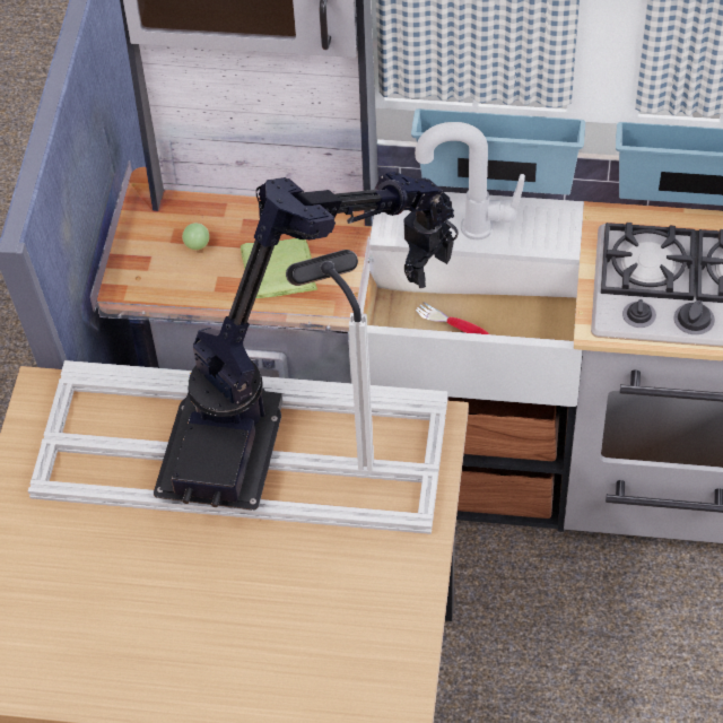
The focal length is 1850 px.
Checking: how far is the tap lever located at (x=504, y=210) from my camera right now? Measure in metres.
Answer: It's about 2.78 metres away.
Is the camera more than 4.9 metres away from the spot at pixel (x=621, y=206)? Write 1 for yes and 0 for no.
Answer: 0
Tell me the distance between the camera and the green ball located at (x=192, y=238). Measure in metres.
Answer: It's 2.80 metres away.
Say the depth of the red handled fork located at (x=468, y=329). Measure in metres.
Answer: About 2.83 metres.
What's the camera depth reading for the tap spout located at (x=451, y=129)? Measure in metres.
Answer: It's 2.65 metres away.
